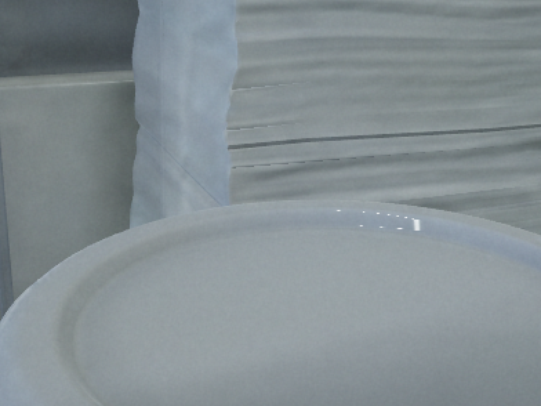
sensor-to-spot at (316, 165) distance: 238 mm
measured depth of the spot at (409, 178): 254 mm
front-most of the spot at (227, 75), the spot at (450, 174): the spot at (227, 75)
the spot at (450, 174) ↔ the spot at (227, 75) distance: 83 mm
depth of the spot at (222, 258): 102 mm
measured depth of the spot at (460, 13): 241 mm
